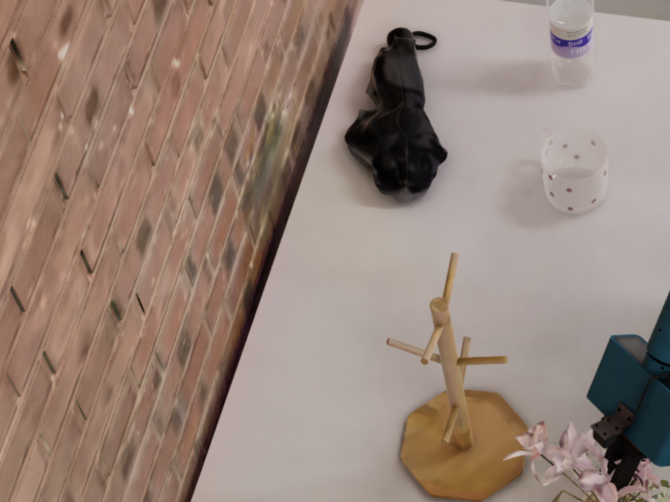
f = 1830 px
In reality, the clear cup at (x=571, y=178) is 0.09 metres wide.
